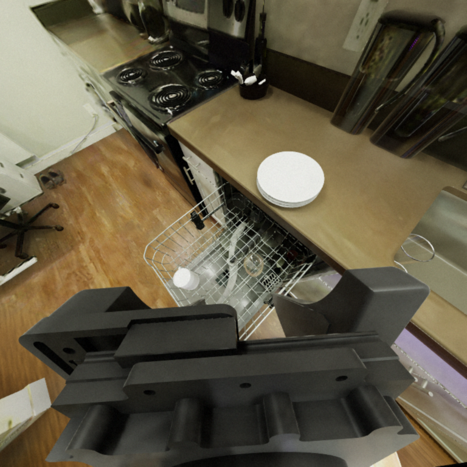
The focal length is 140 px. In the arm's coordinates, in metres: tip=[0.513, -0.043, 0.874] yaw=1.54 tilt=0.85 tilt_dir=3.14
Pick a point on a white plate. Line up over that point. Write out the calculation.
White plate: at (295, 180)
Spot straight below the gripper: (242, 294)
Gap right in the image ≈ 0.206 m
Gap up in the image ≈ 0.331 m
Image right, in the arm's axes = (cos(yaw), sin(yaw)) = (cos(1.54), sin(1.54)) = (0.031, 1.000)
Image up, in the arm's axes = (-sin(yaw), cos(yaw)) = (-1.000, 0.031)
Move = gap right · image right + gap up · image up = 0.206 · (0.031, 1.000) + 0.331 · (-1.000, 0.031) = (-0.325, 0.216) m
Goal = tip + move = (0.513, -0.043) + (-0.325, 0.216) = (0.188, 0.173) m
Length of the move = √((-0.325)² + 0.216²) = 0.390 m
Already lined up (within 0.02 m)? 0.390 ≥ 0.02, so no
